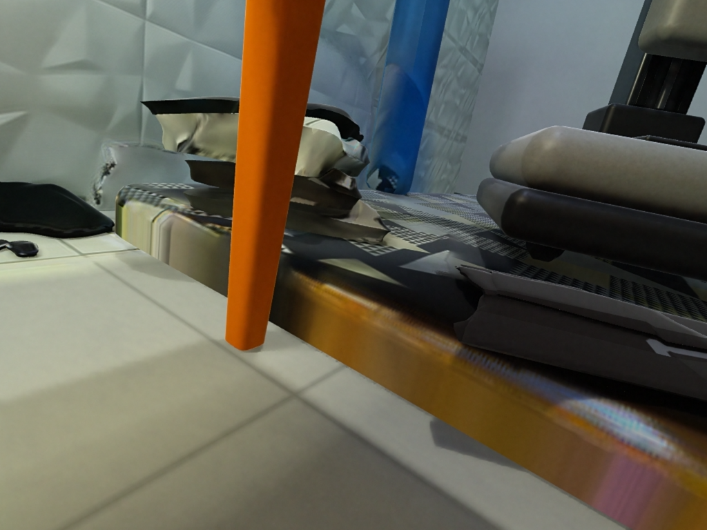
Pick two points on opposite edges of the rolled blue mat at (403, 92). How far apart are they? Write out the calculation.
True span ≈ 16.0 cm
Endpoints: (380, 88), (429, 98)
Span in pixels = √((429 − 380)² + (98 − 88)²) = 50 px
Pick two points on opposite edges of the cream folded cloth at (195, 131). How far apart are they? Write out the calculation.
True span ≈ 5.3 cm
Endpoints: (194, 155), (197, 113)
Span in pixels = √((197 − 194)² + (155 − 113)²) = 42 px
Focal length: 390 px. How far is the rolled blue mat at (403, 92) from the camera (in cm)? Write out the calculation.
Depth = focal length × true span ÷ span in pixels = 390 × 16.0 ÷ 50 = 124.8 cm
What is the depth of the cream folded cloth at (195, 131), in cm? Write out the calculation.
Depth = focal length × true span ÷ span in pixels = 390 × 5.3 ÷ 42 = 49.2 cm
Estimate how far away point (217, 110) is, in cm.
50.4
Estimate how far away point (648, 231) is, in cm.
48.2
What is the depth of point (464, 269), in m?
0.464
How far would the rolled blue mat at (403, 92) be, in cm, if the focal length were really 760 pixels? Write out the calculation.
Depth = focal length × true span ÷ span in pixels = 760 × 16.0 ÷ 50 = 243.2 cm
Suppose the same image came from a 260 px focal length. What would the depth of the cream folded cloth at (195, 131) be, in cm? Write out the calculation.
Depth = focal length × true span ÷ span in pixels = 260 × 5.3 ÷ 42 = 32.8 cm
